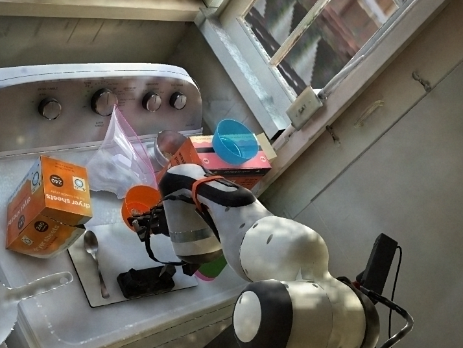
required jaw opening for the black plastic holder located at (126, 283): 0.06 m
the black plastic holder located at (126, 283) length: 0.13 m
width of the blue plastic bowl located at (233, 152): 0.12 m
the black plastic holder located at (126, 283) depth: 1.55 m
